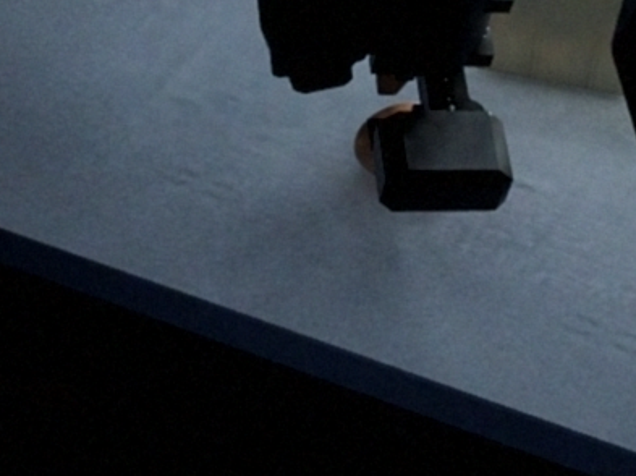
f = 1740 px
Operator: distance camera the spot at pixel (x=405, y=361)
Measure in centimetres.
Robot: 83.4
Operator: Pick the nearer of the spot at pixel (x=449, y=193) and the spot at pixel (x=610, y=167).
Robot: spot at pixel (x=449, y=193)
Operator: Give me the range from the camera to the spot at pixel (x=405, y=248). Measure in centimetres.
Robot: 90.2
Operator: Estimate the camera's range to the spot at pixel (x=513, y=110). Measure in centimetres.
Robot: 100.7
Operator: Less than 200 cm from the camera: is that where the spot at pixel (x=298, y=282) is? Yes or no?
Robot: Yes
Operator: distance from the spot at pixel (x=405, y=361) to the spot at pixel (x=405, y=248)? Measure in centimetres.
Robot: 8.7
